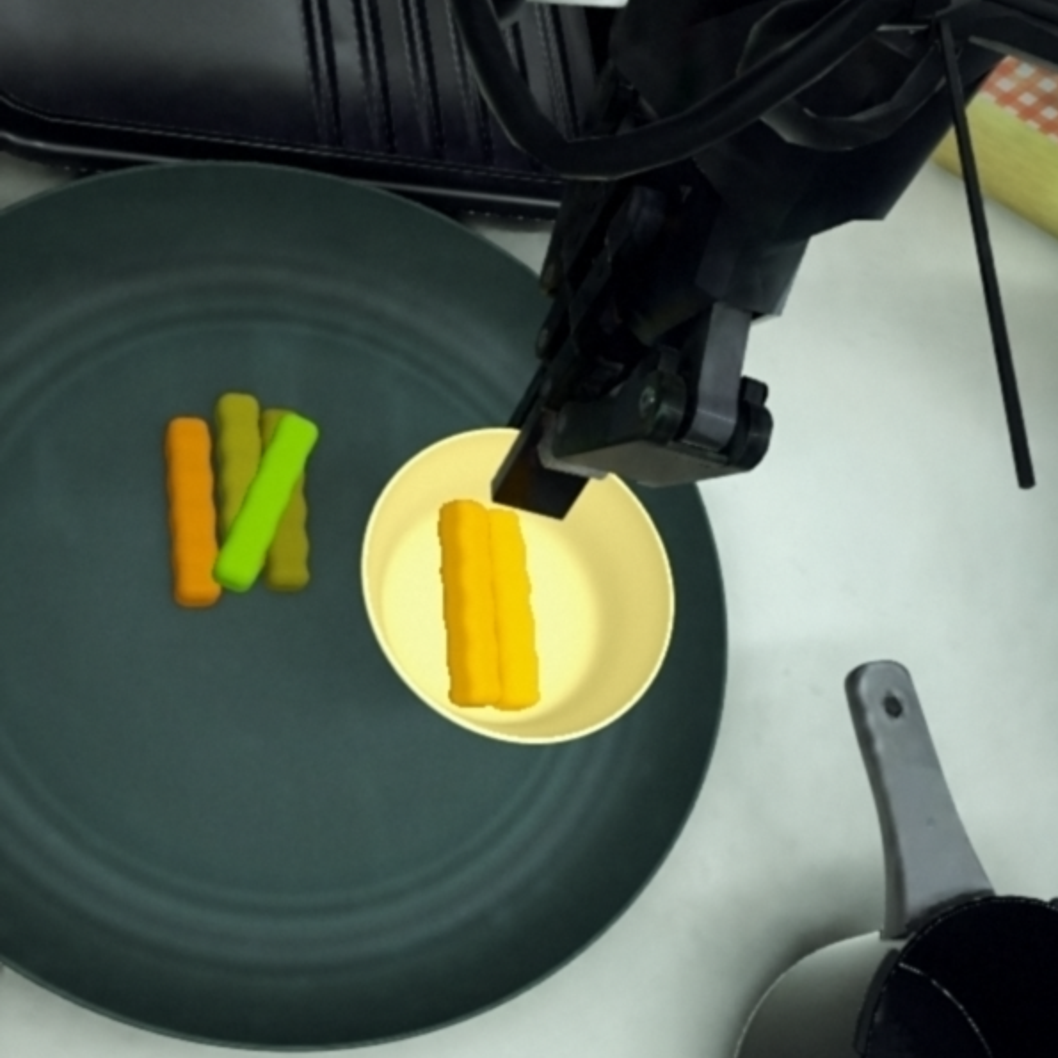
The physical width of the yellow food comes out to 0.013 m.
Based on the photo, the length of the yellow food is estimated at 0.054 m.
